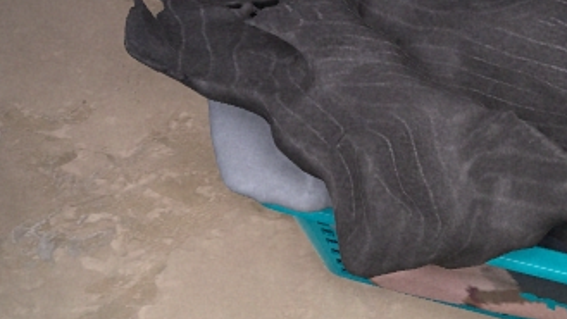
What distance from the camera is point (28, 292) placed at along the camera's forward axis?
3.171 ft

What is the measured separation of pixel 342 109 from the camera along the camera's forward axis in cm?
82.1

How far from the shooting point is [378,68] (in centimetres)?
83.4

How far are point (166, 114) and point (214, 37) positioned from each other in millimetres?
195

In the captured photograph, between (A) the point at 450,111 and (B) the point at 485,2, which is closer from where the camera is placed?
(A) the point at 450,111

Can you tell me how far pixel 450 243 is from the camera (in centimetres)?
79.0

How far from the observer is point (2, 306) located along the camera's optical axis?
0.96 m

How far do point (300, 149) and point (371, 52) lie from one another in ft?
0.22

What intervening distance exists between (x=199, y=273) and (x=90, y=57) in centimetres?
22.6

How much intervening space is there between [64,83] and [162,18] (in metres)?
0.23

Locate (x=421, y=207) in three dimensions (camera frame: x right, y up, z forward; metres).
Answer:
(0.072, -0.025, 0.789)

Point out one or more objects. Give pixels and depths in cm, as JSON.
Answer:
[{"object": "light grey cloth", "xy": [240, 166], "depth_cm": 83.6}]

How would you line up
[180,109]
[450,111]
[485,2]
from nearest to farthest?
[450,111] < [485,2] < [180,109]

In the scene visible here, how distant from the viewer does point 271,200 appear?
2.736 ft

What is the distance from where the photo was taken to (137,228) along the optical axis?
0.99 meters

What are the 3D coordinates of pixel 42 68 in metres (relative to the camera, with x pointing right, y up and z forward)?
(-0.173, 0.065, 1.111)

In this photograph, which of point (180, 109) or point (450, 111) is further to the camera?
point (180, 109)

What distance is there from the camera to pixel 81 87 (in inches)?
43.03
